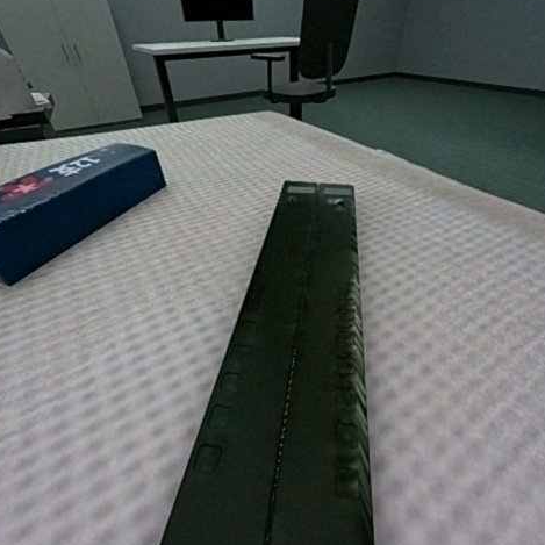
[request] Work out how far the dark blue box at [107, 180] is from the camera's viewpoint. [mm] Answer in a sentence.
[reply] The dark blue box at [107, 180] lies at roughly 243 mm from the camera.
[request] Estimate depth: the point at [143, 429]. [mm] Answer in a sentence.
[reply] From the viewpoint of this photo, the point at [143, 429] is 128 mm away.
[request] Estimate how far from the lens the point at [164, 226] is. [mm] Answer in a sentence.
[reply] The point at [164, 226] sits 249 mm from the camera.
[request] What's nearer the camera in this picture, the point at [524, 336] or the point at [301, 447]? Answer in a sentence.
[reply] In the depth comparison of the point at [524, 336] and the point at [301, 447], the closer one is the point at [301, 447].
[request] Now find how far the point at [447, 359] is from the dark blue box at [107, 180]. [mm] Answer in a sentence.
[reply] From the dark blue box at [107, 180] to the point at [447, 359] it is 273 mm.
